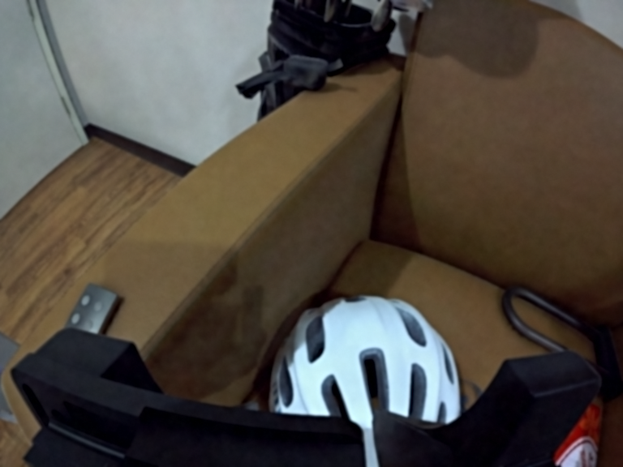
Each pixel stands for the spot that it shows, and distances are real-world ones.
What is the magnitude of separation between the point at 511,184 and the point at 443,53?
0.200 m

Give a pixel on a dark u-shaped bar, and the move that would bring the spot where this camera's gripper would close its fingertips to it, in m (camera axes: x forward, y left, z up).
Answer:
[609,385], offset (0.160, -0.464, -0.149)

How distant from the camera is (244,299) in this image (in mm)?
253

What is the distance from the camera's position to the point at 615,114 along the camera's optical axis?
0.850ft

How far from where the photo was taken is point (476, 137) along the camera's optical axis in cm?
37.8

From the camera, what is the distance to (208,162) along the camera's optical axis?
278 mm

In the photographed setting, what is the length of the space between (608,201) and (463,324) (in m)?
0.283

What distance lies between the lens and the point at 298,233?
29.6 centimetres

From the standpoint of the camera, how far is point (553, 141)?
0.320 meters

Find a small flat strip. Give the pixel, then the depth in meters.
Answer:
(88, 306), 0.174 meters

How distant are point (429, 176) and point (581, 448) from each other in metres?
0.465

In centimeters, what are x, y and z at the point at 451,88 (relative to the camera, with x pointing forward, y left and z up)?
(36.8, -18.7, 19.3)

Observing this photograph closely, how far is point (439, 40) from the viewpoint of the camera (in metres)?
0.348

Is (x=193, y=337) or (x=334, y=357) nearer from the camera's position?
(x=193, y=337)

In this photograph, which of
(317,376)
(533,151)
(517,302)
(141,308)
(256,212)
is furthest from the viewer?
(517,302)

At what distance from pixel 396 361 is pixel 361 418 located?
0.201ft

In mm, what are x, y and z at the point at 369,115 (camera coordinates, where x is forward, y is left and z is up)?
(343, -66, 135)

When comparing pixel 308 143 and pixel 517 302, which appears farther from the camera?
pixel 517 302

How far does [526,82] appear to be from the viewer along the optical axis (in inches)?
12.24
